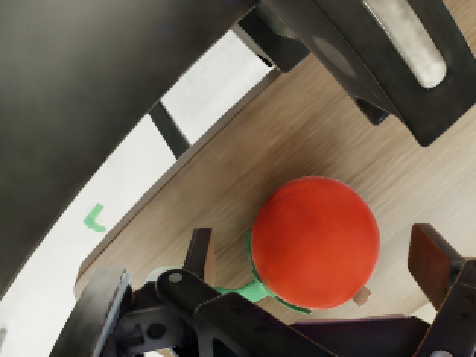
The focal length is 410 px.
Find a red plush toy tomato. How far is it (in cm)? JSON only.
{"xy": [318, 254], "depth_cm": 14.4}
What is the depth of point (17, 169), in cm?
9.1
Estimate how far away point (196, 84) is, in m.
0.818
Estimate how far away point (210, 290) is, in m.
0.109
